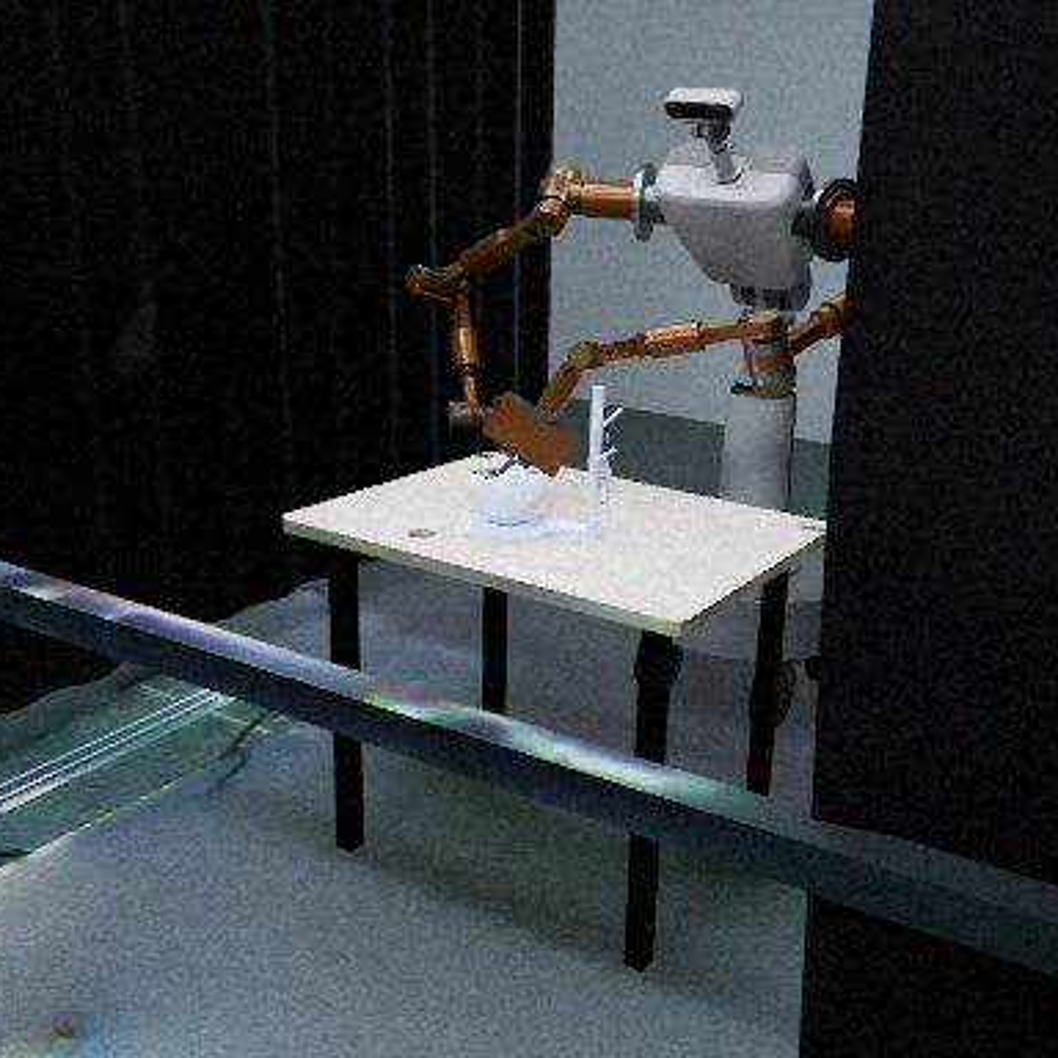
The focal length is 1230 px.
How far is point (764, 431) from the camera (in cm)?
280.4
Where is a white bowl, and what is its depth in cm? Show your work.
Position in the image: (519, 486)
Edges: (468, 493), (548, 493)
Size in the image = 548 − 468 = 80 px
Actual size ≈ 13.4 cm
Depth = focal length × actual size ÷ size in the image = 1230 × 13.4 ÷ 80 = 206.0 cm
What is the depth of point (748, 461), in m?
2.829
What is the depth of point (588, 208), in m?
2.668
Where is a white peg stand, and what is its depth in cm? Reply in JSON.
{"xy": [535, 527], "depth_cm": 209.9}
